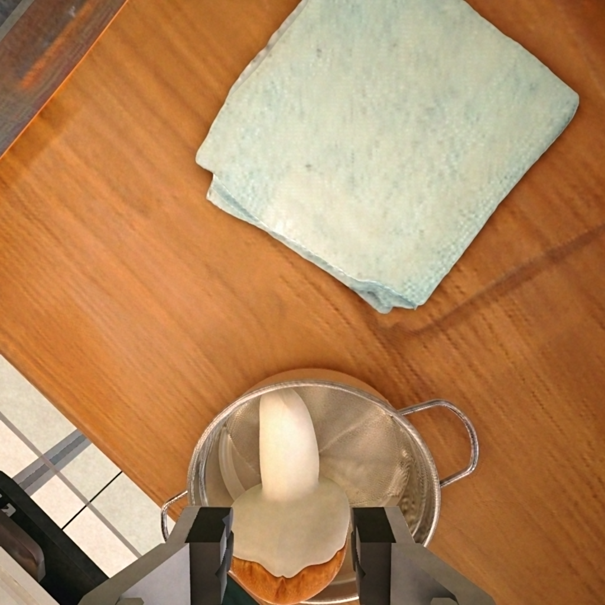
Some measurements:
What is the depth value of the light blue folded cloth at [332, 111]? 134 mm
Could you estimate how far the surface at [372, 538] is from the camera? 93 mm
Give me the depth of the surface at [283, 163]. 138 mm
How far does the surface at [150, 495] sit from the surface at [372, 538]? 134 mm
